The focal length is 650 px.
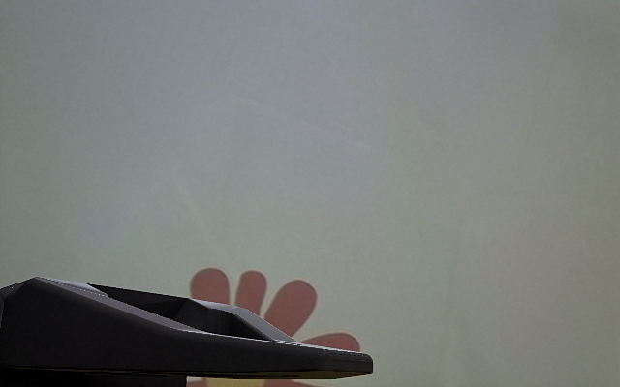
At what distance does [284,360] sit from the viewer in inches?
4.55

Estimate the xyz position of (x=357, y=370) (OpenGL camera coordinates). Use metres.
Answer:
(0.009, -0.032, -0.118)

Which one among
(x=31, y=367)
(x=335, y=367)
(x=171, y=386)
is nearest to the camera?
(x=335, y=367)

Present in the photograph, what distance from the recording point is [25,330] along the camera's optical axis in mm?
141

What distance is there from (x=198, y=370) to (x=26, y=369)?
5.2 centimetres

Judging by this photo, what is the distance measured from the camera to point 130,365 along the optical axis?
12.8cm

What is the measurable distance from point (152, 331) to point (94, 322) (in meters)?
0.01

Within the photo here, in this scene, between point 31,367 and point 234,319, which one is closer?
point 31,367

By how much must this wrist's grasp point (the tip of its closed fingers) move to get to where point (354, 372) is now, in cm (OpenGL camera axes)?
(0.4, 1.4, -1.2)

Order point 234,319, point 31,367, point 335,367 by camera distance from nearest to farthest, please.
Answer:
point 335,367 < point 31,367 < point 234,319

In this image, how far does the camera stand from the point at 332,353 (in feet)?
0.38

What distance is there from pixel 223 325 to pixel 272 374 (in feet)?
0.17

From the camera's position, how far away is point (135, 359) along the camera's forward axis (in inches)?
5.03

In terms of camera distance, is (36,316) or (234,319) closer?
(36,316)

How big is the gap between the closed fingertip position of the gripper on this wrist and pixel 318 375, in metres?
0.02

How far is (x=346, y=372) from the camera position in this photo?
4.68 inches

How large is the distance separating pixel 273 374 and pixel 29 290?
0.198 ft

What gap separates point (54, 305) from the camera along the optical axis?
0.459 feet

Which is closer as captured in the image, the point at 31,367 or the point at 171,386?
the point at 31,367

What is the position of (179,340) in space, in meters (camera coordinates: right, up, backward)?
(-0.025, -0.028, -0.125)

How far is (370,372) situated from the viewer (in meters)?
0.12

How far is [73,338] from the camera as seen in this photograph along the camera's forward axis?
0.444ft

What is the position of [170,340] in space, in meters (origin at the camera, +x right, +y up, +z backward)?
(-0.027, -0.028, -0.126)
